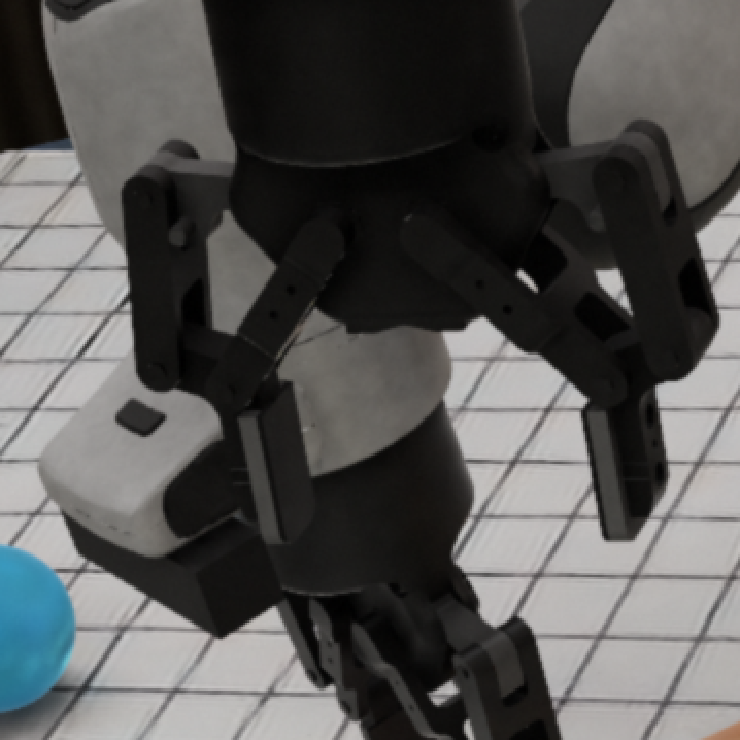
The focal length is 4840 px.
deeper object, point (609,534) vs point (710,73)	point (710,73)
point (157,330) depth estimate	1.22 meters
3D distance between point (231,353) and point (710,73)	0.24 meters
point (334,120) range from camera	1.15 meters
point (231,353) camera depth	1.22 meters
closer to viewer point (561,487) vs point (421,217)	point (421,217)
